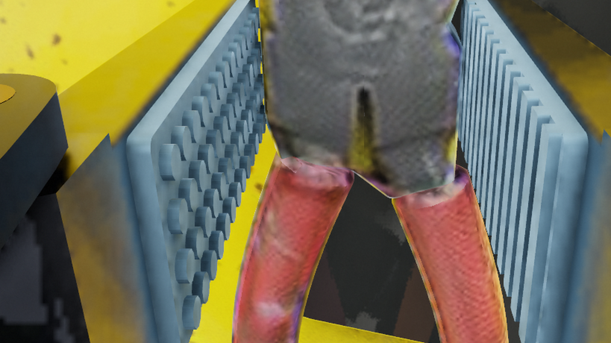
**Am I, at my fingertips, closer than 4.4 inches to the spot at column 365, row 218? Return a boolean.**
true

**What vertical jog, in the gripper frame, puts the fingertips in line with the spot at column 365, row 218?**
down by 51 millimetres

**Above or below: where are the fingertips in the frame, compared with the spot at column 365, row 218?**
above

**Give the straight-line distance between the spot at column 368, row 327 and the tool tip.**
94 millimetres

